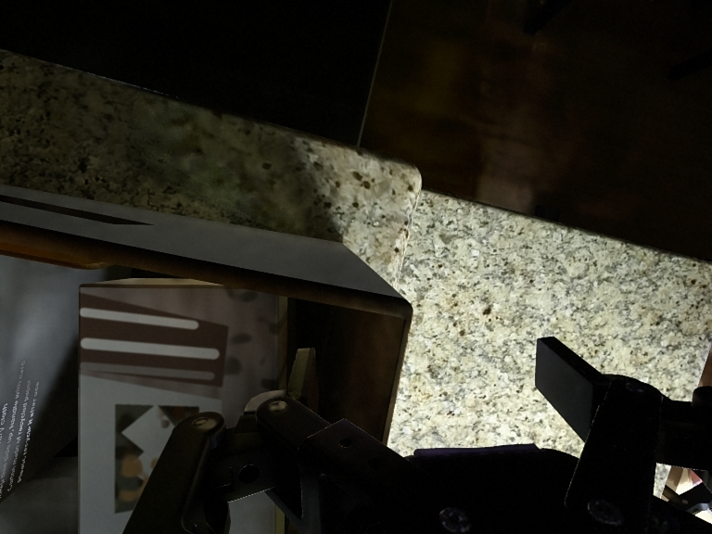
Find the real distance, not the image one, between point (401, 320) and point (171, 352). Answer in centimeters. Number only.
8.6
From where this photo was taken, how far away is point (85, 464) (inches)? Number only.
5.5
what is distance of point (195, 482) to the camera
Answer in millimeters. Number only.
82
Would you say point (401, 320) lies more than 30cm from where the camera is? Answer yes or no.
No.
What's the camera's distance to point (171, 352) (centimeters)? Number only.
14.1
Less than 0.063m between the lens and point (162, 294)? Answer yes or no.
No.
